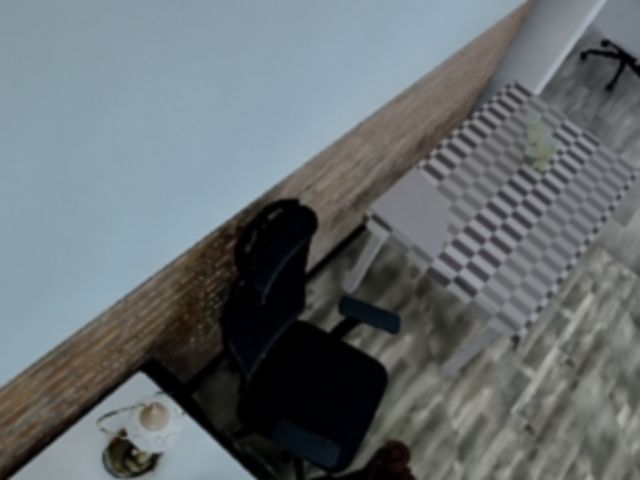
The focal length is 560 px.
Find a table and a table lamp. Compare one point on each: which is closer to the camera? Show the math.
Table: at (511, 259), depth ≈ 235.7 cm
Table lamp: at (130, 450), depth ≈ 158.3 cm
Compare the depths: 158.3 < 235.7
Answer: table lamp
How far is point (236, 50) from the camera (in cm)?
82.4
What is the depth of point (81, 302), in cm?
97.0
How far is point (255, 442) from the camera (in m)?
2.455
